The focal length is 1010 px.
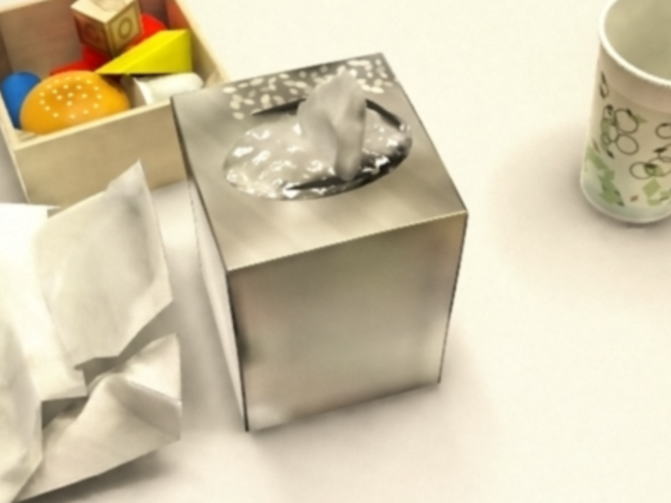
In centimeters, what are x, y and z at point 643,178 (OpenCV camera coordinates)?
(17.1, -4.0, 57.3)

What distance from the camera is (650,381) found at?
534 mm

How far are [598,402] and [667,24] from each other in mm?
218

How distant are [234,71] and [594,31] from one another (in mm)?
253

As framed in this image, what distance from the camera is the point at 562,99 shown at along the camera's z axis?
0.68m

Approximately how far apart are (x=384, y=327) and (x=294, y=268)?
73mm

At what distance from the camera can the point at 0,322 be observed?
19.45 inches

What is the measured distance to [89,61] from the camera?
2.110ft

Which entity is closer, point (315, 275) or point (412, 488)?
point (315, 275)

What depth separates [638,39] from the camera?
0.59 meters

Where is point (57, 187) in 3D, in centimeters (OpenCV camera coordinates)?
(-16.2, -3.7, 58.4)

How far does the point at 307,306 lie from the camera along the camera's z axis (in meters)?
0.44

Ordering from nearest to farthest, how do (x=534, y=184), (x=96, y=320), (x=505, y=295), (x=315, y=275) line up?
(x=315, y=275), (x=96, y=320), (x=505, y=295), (x=534, y=184)

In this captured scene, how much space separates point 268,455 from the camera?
501 mm

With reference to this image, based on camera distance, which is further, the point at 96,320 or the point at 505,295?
the point at 505,295

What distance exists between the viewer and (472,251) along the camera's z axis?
59.1 cm

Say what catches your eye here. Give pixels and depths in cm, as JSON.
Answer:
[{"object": "grey tissue box", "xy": [375, 243], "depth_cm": 42.7}, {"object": "white crumpled tissue", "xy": [10, 342], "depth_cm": 49.0}, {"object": "yellow block", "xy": [151, 56], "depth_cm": 61.1}, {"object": "paper cup", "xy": [653, 86], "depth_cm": 52.1}]

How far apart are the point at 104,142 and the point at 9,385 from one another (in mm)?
156
